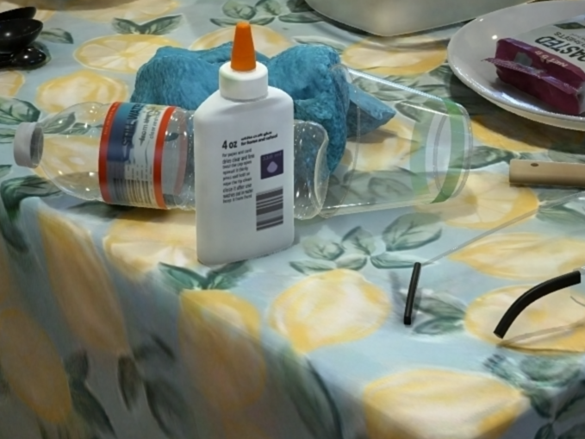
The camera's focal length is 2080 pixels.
Estimate depth: the white glue bottle seen at [240, 229].
Options: 5.72 m | 2.66 m | 1.24 m | 0.57 m
1.24 m
The seaweed snack package seen at [582, 62] vs pixel [550, 389]: is the first one nearer the camera?
Options: No | Yes
No
How far from the camera would you say the clear plastic bottle seen at [153, 171] is?
Options: 3.44 m | 2.09 m | 1.27 m
1.27 m
How far do you reckon the seaweed snack package seen at [582, 62] is from the white glue bottle seen at [240, 229]?
Options: 0.52 m | 0.32 m
0.32 m
In three-dimensional space, how far apart are pixel [569, 399] and the clear plastic bottle seen at [153, 171]?
Options: 0.30 m | 0.18 m | 0.10 m
0.30 m
Give the depth of pixel [569, 399] relative to the camera.
Options: 0.58 m | 1.13 m
1.13 m
